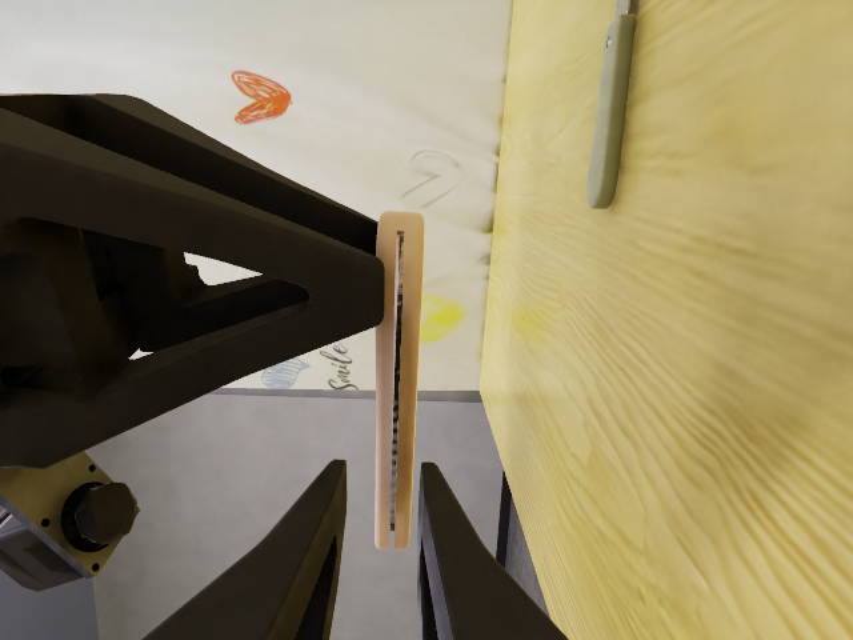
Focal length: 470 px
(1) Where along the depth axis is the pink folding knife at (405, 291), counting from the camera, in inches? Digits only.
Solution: 3.9
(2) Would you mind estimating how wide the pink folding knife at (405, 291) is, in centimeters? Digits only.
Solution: 1.0
